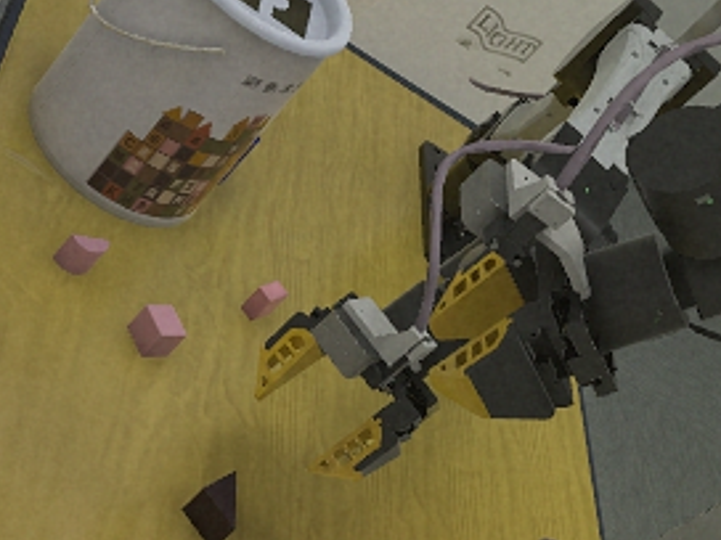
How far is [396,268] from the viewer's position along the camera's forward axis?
1606mm

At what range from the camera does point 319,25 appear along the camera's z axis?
1358 mm

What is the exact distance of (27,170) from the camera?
4.383ft

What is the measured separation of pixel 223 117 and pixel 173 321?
167mm

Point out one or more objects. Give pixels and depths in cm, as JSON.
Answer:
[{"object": "white shape sorter bucket", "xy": [125, 101], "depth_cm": 131.2}, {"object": "pink cube", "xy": [163, 324], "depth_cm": 127.2}, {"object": "dark brown triangle block", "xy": [208, 517], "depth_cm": 118.5}]

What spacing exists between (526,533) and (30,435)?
49.5 cm

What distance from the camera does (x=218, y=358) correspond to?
1.34m

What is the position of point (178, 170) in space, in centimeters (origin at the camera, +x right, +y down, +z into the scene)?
(-14.6, -8.0, 134.9)

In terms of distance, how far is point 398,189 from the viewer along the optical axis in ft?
5.62

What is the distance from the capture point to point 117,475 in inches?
46.42

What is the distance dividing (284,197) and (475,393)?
0.66 metres

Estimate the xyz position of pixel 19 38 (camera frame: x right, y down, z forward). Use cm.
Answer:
(-29.5, -20.1, 144.9)

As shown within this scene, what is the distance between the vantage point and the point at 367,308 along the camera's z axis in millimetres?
1120

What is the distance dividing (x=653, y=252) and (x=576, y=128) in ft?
1.01

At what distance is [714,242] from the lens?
34.31 inches
